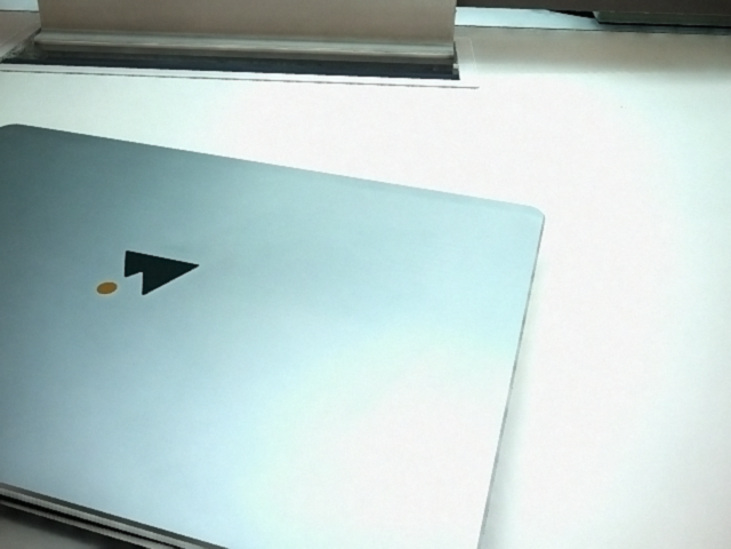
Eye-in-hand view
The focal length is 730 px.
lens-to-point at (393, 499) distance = 22.8 centimeters
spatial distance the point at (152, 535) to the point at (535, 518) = 12.5 centimeters
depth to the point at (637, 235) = 39.7 centimeters
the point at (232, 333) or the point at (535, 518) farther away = the point at (232, 333)
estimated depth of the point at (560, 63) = 61.3 centimeters
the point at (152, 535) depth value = 22.0 centimeters
